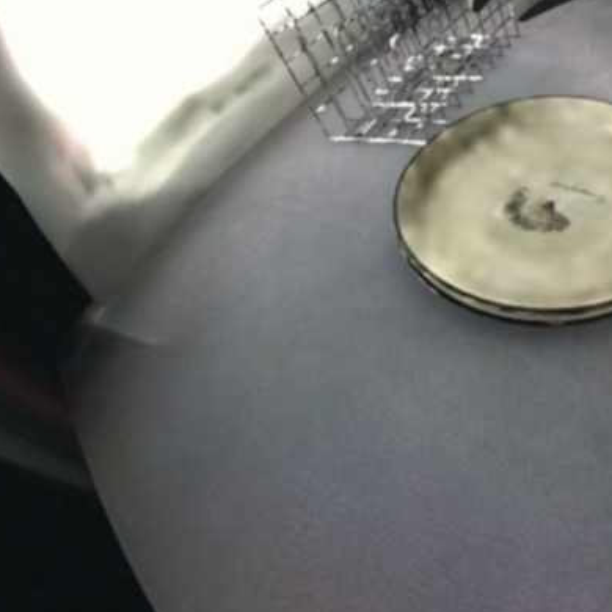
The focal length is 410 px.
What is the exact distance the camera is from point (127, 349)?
35.5 cm

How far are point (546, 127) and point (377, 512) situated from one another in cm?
25.9

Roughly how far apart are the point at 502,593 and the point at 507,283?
0.474 feet

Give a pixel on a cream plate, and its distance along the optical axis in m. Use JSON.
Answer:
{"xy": [557, 190], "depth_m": 0.203}

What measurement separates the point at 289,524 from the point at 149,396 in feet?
0.534

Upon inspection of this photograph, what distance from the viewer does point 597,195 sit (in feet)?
0.615

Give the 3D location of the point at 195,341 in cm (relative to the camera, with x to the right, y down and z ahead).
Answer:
(-8.5, 2.7, 31.0)

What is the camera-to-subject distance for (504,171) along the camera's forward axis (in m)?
0.233

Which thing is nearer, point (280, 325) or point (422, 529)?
point (422, 529)

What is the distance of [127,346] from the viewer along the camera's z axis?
358 millimetres

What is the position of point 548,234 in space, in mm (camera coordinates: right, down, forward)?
(129, -38, 191)

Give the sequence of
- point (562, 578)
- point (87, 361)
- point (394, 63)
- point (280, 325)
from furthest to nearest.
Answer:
point (394, 63) > point (87, 361) > point (280, 325) > point (562, 578)

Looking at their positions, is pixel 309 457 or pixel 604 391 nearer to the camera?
pixel 604 391

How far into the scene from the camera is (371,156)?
1.119 feet

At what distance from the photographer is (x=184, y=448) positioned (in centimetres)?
25.4

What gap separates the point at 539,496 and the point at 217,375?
21.0 cm

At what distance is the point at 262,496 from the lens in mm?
207

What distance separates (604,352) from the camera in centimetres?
15.7
